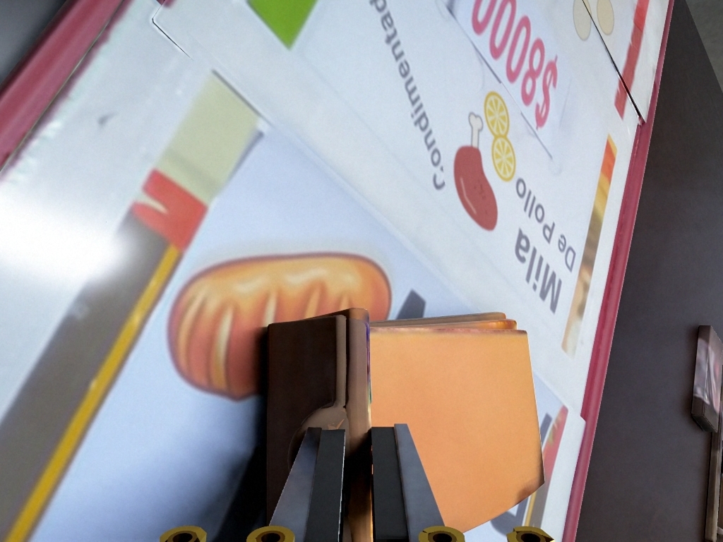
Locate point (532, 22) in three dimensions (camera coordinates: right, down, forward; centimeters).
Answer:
(12.4, -18.1, 45.8)

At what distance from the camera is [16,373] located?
0.20 metres

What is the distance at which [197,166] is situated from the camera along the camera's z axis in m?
0.25

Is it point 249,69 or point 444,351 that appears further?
point 444,351

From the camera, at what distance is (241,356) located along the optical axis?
0.26 meters

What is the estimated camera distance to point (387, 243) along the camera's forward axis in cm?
32.1

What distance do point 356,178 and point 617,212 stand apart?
33.9 cm

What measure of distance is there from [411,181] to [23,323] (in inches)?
8.26

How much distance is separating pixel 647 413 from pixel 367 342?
502 millimetres

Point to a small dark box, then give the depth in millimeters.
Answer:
(709, 362), 729 millimeters

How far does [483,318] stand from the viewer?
1.210ft

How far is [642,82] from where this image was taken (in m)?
0.62

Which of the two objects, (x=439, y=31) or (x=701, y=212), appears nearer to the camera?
(x=439, y=31)

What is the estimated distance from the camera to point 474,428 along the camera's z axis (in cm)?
33.0

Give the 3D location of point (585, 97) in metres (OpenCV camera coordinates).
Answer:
(0.185, -0.143, 0.521)

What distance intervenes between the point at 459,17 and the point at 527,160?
0.11 metres

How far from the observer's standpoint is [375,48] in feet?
1.09

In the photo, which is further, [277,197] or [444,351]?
[444,351]
